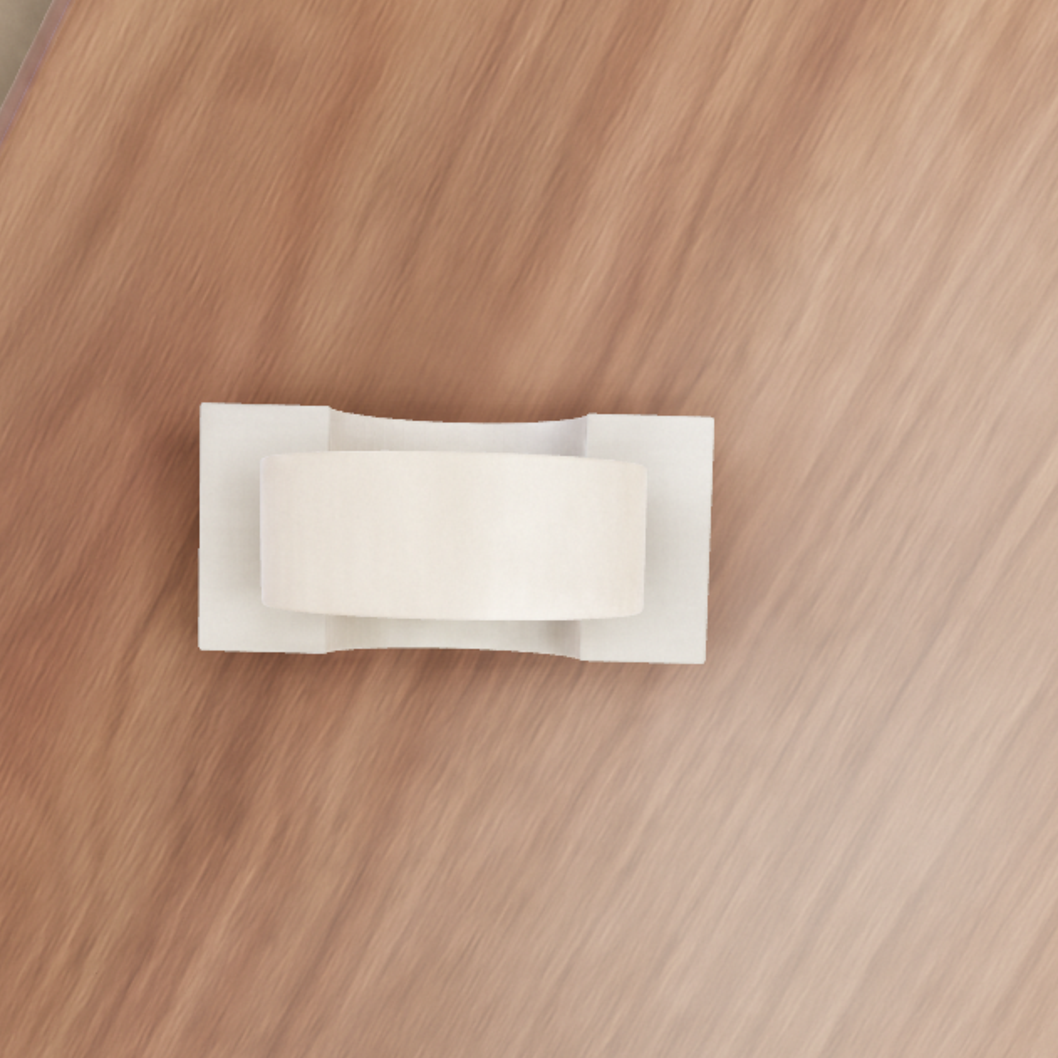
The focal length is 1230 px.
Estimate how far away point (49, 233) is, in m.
0.172
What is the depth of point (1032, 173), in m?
0.169
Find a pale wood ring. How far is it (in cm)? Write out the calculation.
Pixel: (401, 515)
Edges: (260, 535), (645, 535)
Apparent size = 645 - 260 = 385 px
Actual size: about 3.8 cm
Distance from the camera = focal length * actual size / apparent size = 1230 * 3.8 / 385 = 12.1 cm
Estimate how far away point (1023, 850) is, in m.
0.178
